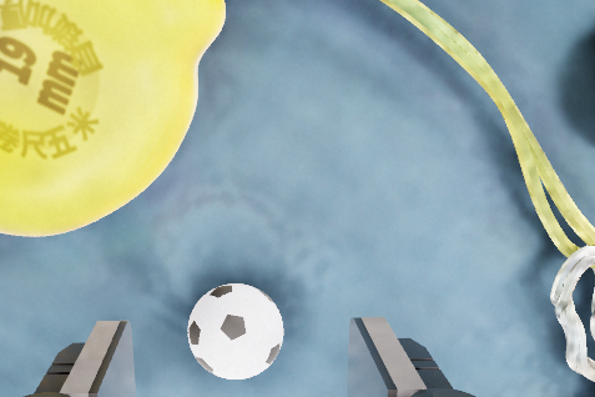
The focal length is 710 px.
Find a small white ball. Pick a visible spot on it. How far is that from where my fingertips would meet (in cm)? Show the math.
Where the fingertips would meet: pixel (240, 366), depth ≈ 15.5 cm
Small white ball: pixel (222, 336), depth ≈ 16.1 cm
Ahead = object depth - fingertip depth = 16.1 - 15.5 = 0.6 cm
Right of the fingertips ≈ -0.4 cm
Down from the fingertips ≈ -0.6 cm
Distance = sqrt(ahead^2 + right^2 + down^2) = sqrt(0.6^2 + (-0.4)^2 + (-0.6)^2) = 0.9 cm
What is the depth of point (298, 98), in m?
0.17
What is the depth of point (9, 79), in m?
0.13
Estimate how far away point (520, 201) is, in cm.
17.2
